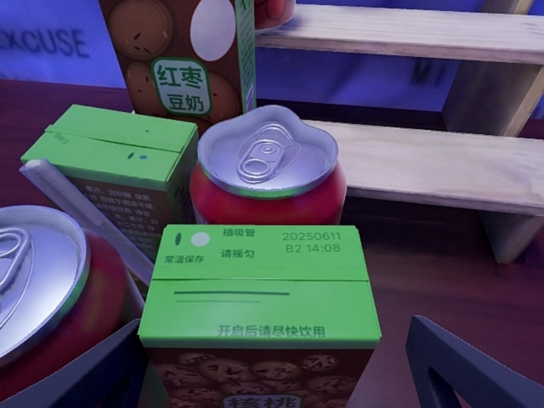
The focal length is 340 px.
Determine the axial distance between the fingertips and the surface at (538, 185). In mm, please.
106
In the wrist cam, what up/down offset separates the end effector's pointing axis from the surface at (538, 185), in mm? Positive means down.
-10
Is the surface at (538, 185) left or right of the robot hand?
right
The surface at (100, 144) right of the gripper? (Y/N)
N
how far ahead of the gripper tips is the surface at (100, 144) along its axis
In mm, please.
64
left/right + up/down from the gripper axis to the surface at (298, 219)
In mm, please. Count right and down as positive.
8, -27
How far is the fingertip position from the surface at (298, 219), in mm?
39
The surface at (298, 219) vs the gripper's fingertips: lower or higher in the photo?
higher
